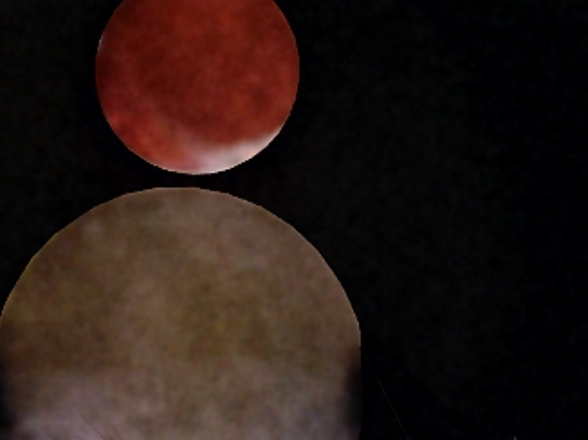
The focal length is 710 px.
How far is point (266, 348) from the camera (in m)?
0.085
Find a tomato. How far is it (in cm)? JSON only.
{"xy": [184, 58], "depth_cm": 14.8}
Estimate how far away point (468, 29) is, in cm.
18.5
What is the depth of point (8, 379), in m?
0.092
